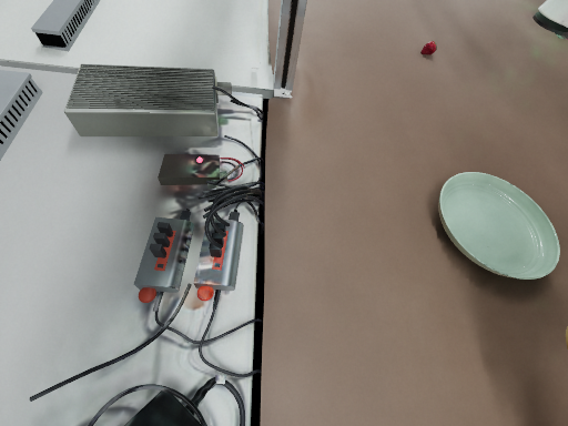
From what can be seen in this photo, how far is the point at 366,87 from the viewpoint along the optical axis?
64.5cm

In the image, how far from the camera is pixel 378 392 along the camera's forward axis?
331 mm

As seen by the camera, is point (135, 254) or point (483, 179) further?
point (483, 179)

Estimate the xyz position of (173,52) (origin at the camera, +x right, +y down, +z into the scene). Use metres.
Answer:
(-0.250, -0.363, 0.630)

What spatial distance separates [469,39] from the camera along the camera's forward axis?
0.846m

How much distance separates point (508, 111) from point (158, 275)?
2.757 feet

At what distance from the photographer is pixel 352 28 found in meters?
0.779

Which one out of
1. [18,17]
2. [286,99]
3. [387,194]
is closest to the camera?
[387,194]

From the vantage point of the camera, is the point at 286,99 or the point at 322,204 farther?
the point at 286,99

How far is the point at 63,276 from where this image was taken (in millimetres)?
359

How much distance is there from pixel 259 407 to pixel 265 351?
16.4 cm

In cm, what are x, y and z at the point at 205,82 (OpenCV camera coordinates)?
(-14.2, -23.7, 50.5)

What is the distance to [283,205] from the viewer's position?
44.6cm

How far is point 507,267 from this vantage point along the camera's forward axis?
17.24 inches

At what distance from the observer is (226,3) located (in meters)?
0.776

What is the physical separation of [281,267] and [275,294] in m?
0.038

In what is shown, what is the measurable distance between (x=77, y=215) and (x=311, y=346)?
37.5 cm
